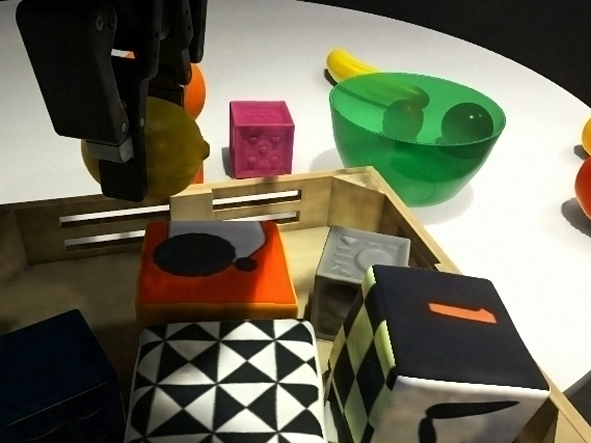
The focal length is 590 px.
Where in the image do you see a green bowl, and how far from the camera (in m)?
(421, 137), 0.583 m

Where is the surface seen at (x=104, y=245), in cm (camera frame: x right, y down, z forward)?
(-14.0, 1.7, 43.2)

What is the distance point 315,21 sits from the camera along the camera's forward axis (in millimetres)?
994

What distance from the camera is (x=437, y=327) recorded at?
0.889 ft

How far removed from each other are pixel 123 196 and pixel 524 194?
40.6 centimetres

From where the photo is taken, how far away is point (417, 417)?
263 mm

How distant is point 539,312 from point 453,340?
0.186 m

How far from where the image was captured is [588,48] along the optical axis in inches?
72.29

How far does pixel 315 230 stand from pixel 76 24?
0.982ft

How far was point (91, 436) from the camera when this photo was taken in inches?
11.53

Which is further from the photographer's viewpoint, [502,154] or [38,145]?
[502,154]

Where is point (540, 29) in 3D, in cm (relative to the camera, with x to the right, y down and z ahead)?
(71.5, -56.0, 169.9)

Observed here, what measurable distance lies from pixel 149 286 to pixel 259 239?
0.232 ft

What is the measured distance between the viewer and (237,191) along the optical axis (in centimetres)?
43.8

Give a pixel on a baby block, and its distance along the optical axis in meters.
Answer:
(429,402), 0.255 meters

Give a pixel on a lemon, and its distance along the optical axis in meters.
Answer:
[171,129], 0.288 meters

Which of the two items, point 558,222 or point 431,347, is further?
point 558,222

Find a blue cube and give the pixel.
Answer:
[32,402]

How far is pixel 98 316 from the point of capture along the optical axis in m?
0.383

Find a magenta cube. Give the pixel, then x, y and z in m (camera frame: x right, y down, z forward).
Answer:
(248,127), at (-0.041, -0.083, 0.519)

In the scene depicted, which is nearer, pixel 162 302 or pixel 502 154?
pixel 162 302

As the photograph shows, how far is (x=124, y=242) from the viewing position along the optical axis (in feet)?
1.433
